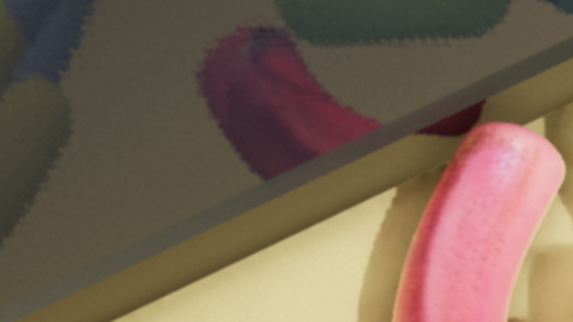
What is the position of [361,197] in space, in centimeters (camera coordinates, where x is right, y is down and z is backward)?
(1.3, 0.6, -57.2)

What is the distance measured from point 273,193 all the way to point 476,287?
41mm

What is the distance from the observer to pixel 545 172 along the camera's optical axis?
1.840ft

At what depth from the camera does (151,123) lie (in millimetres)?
495

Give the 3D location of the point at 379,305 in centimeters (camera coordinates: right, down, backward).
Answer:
(1.6, 2.5, -56.3)

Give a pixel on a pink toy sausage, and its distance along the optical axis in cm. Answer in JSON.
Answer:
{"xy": [456, 294], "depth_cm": 54.5}

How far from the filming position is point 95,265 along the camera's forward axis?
519 millimetres

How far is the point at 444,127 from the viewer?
56.8 cm

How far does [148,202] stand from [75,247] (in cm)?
1.3

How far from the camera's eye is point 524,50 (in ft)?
1.75

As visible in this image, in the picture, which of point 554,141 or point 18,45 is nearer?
point 18,45

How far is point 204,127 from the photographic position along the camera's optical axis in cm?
50.3

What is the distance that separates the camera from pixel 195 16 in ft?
1.57

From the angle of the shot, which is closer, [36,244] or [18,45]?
[18,45]

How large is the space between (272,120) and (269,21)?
0.085 ft

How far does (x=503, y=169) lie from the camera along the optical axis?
1.831 feet

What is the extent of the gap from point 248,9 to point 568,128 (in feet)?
0.37

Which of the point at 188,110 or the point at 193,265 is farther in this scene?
the point at 193,265
